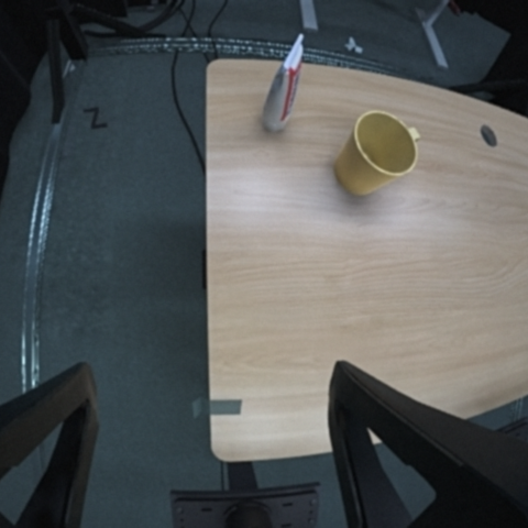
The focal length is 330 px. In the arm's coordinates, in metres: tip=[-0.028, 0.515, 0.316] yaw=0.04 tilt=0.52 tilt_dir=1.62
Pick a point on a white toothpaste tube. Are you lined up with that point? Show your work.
White toothpaste tube: at (272, 117)
Where the gripper would land: (213, 323)
Gap right in the picture: about 0.080 m
Gap up in the picture: about 0.265 m
Picture right, in the arm's axes = (cos(yaw), sin(yaw)) = (cos(0.04), sin(0.04)) = (0.999, 0.040)
Picture up, in the arm's axes = (-sin(yaw), cos(yaw)) = (-0.040, 0.999)
Move = gap right * picture right + gap up * picture up = 0.080 * (0.999, 0.040) + 0.265 * (-0.040, 0.999) = (0.069, 0.268) m
New position = tip + move = (-0.028, 0.515) + (0.069, 0.268) = (0.041, 0.783) m
Length of the move = sqrt(0.069^2 + 0.268^2) = 0.277 m
Lined up (within 0.02 m)? 0.277 >= 0.02, so no
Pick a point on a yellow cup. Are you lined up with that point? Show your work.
Yellow cup: at (365, 161)
Where the gripper would land: (213, 323)
Gap right in the picture: about 0.174 m
Gap up in the picture: about 0.179 m
Picture right, in the arm's axes = (cos(yaw), sin(yaw)) = (cos(0.04), sin(0.04)) = (0.999, 0.040)
Picture up, in the arm's axes = (-sin(yaw), cos(yaw)) = (-0.040, 0.999)
Move = gap right * picture right + gap up * picture up = 0.174 * (0.999, 0.040) + 0.179 * (-0.040, 0.999) = (0.167, 0.186) m
New position = tip + move = (-0.028, 0.515) + (0.167, 0.186) = (0.139, 0.701) m
Length of the move = sqrt(0.167^2 + 0.186^2) = 0.250 m
Lined up (within 0.02 m)? 0.250 >= 0.02, so no
